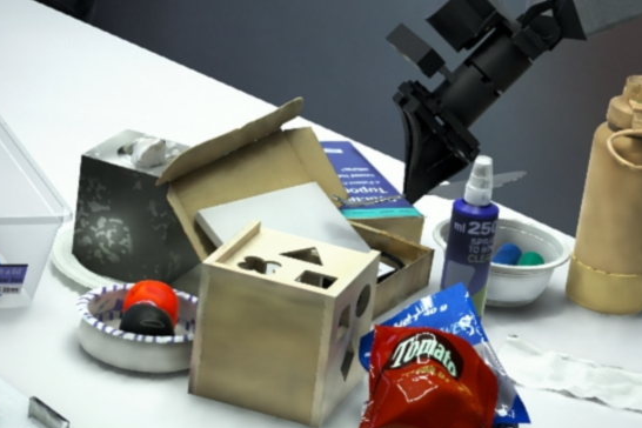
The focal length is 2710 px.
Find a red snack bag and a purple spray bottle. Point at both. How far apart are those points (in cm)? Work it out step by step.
Red snack bag: pixel (409, 372), depth ~ 260.9 cm
Purple spray bottle: pixel (468, 229), depth ~ 289.2 cm
Offset in the image plane ~ 15.2 cm
Depth offset = 289.2 - 260.9 = 28.3 cm
Straight-line distance = sqrt(offset in the image plane**2 + depth offset**2) = sqrt(15.2**2 + 28.3**2) = 32.1 cm
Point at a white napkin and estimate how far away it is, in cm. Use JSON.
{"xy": [595, 383], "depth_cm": 285.1}
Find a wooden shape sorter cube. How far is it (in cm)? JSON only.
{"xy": [299, 368], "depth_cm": 264.9}
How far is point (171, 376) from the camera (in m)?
2.73
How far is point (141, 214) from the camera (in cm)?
289.6
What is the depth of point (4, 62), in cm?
355.2
